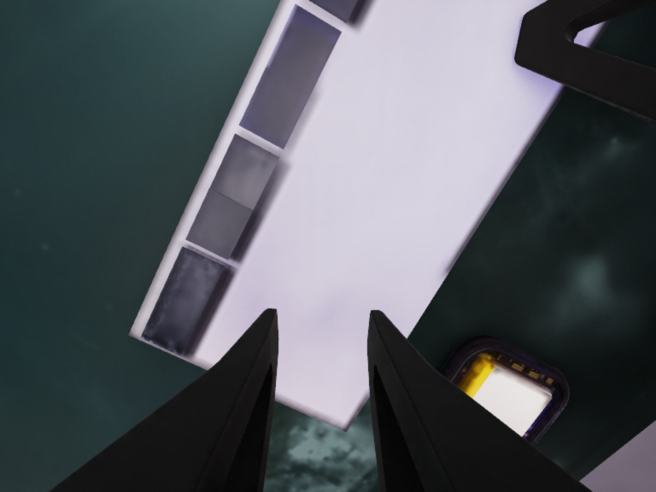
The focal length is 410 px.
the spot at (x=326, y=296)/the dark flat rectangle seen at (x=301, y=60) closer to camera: The dark flat rectangle seen at (x=301, y=60)
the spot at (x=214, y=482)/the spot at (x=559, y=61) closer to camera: The spot at (x=214, y=482)
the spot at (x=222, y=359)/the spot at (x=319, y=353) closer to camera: The spot at (x=222, y=359)
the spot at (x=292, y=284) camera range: 0.148 meters
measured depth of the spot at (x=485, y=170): 0.140 meters
